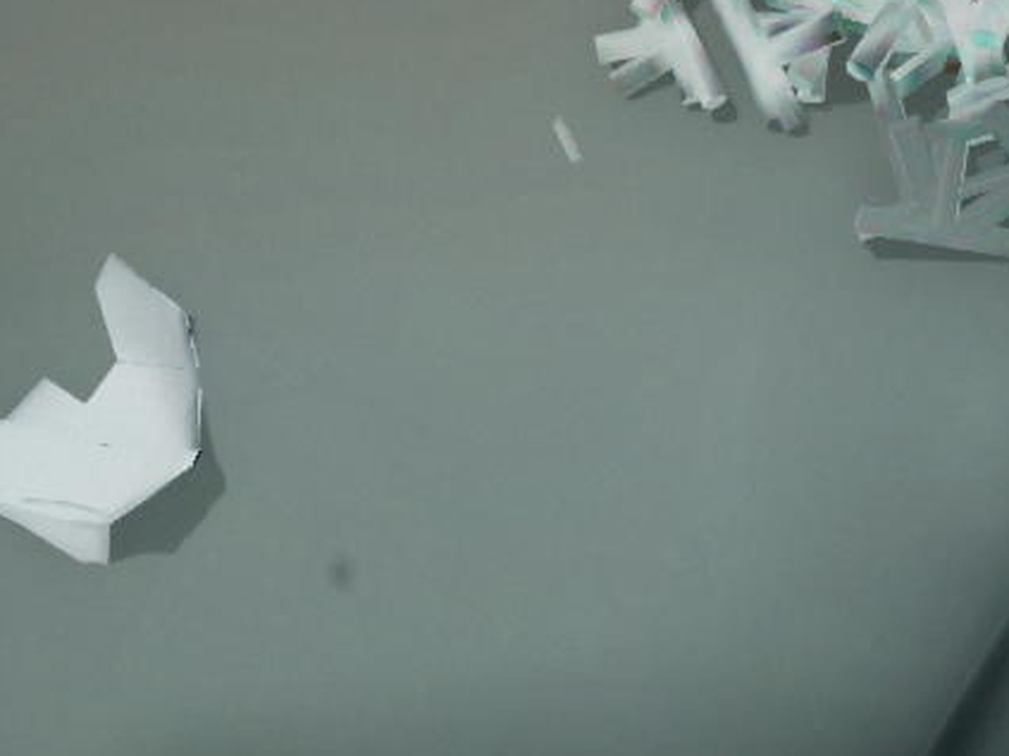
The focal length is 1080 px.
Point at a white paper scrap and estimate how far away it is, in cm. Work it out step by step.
Location: (34, 447)
Opposite edges: (20, 524), (186, 317)
Size in pixels = sqrt((186 - 20)^2 + (524 - 317)^2) = 265 px
Physical size: about 3.5 cm
Distance from the camera = focal length * physical size / size in pixels = 1080 * 3.5 / 265 = 14.3 cm
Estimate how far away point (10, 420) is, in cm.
15.4
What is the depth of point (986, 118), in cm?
11.8
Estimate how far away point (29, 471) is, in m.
0.15
